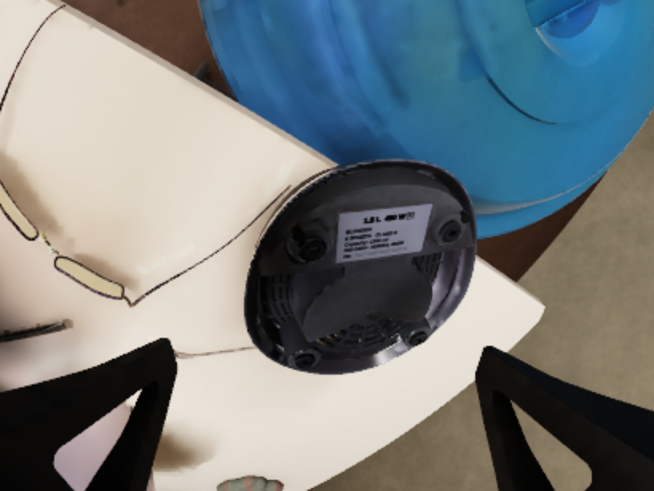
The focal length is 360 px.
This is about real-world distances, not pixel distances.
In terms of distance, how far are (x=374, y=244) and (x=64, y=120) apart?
19.1 cm

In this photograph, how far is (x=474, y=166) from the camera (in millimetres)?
263

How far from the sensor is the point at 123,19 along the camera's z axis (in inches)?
28.08

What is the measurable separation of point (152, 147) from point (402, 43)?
6.28 inches

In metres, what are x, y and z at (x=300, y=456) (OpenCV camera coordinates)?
(-0.040, 0.315, 0.471)

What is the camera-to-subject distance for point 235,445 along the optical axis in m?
0.404

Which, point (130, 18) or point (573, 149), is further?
point (130, 18)

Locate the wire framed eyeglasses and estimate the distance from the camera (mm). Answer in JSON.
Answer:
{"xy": [70, 271], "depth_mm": 183}

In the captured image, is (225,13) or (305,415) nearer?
(225,13)

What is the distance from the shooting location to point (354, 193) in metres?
0.186

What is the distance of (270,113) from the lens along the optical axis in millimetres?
250

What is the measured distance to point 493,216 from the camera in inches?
14.83

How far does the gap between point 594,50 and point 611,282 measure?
1701mm

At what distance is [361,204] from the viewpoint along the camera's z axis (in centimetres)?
19.1

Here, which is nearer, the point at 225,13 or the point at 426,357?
the point at 225,13

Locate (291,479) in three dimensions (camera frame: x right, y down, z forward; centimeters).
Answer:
(-6.4, 41.0, 53.6)

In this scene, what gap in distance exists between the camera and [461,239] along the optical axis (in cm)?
22.8

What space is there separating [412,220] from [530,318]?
301 mm
